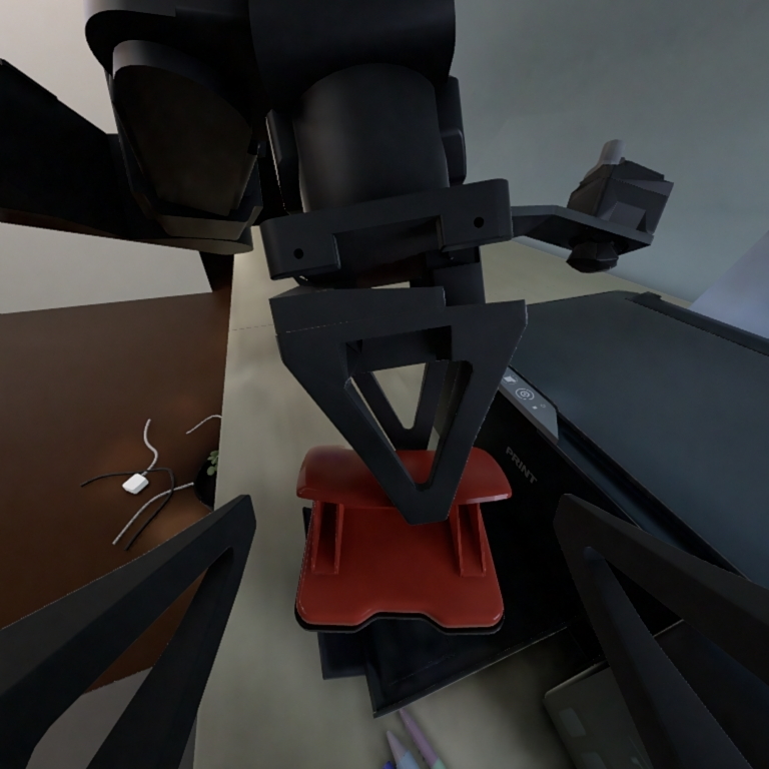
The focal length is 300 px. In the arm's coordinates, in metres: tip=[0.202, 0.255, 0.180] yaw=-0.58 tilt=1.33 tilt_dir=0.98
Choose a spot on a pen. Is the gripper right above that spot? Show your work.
Pen: pixel (413, 725)
Going straight down, the gripper lands at: (396, 599)
Offset right in the picture ≈ 0.016 m
Offset up in the picture ≈ -0.030 m
Picture right, in the arm's axes = (cos(yaw), sin(yaw)) = (cos(-0.58), sin(-0.58)) = (0.836, -0.548)
Picture up, in the arm's axes = (-sin(yaw), cos(yaw)) = (0.548, 0.836)
Move = offset right · picture right + offset up · picture up = 0.016 · (0.836, -0.548) + (-0.030) · (0.548, 0.836) = (-0.003, -0.034) m
Target = tip + move = (0.202, 0.255) + (-0.003, -0.034) = (0.199, 0.221) m
Length of the move = √((-0.003)² + (-0.034)²) = 0.034 m
Lined up (within 0.02 m)? 0.034 ≥ 0.02, so no
